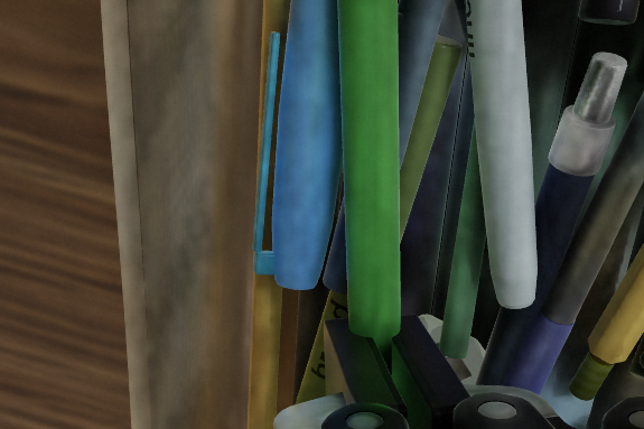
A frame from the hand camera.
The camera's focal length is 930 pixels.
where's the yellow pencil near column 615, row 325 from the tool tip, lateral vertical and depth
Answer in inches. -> Right by 2 inches / up by 0 inches / forward by 0 inches.
